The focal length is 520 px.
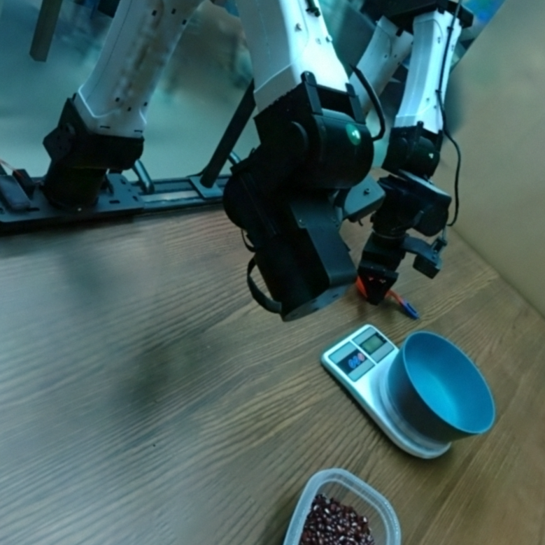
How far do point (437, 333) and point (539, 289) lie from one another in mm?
485

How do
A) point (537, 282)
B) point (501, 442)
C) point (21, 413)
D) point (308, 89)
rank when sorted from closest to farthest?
point (308, 89)
point (21, 413)
point (501, 442)
point (537, 282)

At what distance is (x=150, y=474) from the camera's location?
0.540 metres

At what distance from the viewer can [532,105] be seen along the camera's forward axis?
1.183 metres

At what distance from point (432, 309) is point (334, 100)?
0.737m

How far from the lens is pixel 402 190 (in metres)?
0.795

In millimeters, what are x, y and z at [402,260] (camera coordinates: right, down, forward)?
(290, -26, 1122)

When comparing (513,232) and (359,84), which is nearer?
(359,84)

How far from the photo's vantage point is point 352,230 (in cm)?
109.9

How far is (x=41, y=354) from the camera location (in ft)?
1.884

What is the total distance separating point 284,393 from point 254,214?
353 mm

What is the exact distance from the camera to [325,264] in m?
0.386

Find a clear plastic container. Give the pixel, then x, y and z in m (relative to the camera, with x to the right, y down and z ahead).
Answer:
(343, 485), at (0.079, 0.235, 0.565)

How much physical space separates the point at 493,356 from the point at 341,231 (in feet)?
1.344

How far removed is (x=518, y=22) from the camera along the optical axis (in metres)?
1.152

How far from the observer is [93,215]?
70.3 centimetres

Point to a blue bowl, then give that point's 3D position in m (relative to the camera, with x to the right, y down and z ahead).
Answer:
(417, 376), at (0.230, 0.163, 0.797)

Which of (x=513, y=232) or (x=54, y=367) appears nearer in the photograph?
(x=54, y=367)

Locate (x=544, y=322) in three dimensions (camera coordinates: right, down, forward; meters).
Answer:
(0.711, 0.130, 1.290)
